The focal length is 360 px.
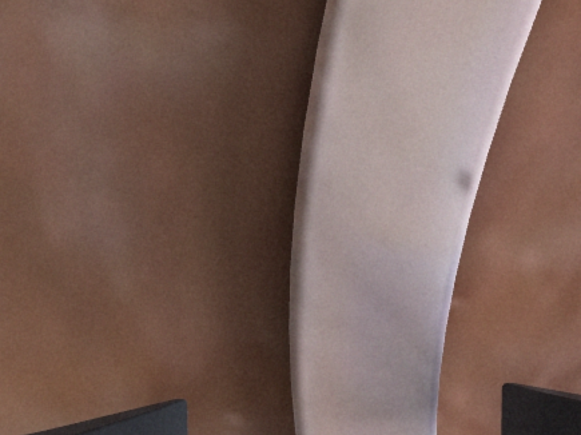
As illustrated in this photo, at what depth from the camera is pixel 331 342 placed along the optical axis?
7.5cm

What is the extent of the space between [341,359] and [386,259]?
0.03m

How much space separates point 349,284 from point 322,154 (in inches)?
1.03

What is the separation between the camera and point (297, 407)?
3.29 inches

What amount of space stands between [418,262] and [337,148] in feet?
0.09

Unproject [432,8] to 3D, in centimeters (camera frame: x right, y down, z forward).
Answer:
(2.2, -3.2, 5.2)

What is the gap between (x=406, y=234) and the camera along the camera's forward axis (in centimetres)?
6.5

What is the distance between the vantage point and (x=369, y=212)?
0.07 meters

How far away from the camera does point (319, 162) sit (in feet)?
0.21

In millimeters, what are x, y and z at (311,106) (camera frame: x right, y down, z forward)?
(4, -19, 61)

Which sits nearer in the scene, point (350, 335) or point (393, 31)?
point (393, 31)

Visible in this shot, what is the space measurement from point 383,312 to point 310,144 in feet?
0.12

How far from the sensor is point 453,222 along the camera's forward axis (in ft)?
0.21

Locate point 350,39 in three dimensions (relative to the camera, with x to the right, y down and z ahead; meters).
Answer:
(0.010, -0.028, 0.055)

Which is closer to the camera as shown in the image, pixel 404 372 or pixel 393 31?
pixel 393 31

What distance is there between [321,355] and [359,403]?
0.02 metres

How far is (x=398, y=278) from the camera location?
0.225 ft

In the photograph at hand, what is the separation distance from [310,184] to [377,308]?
0.03 meters

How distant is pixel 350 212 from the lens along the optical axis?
65 mm

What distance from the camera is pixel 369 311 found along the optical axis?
0.07 m
